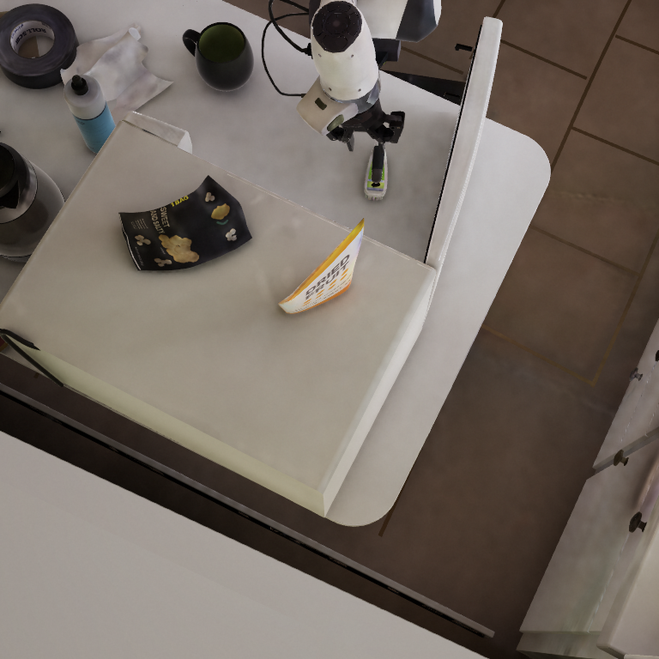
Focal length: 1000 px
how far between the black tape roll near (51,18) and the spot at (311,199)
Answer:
Approximately 0.60m.
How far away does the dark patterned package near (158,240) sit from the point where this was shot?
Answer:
Approximately 1.40m.
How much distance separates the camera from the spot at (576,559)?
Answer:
Approximately 2.02m.
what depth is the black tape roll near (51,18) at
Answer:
Approximately 1.86m.
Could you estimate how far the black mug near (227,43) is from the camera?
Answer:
Approximately 1.86m.
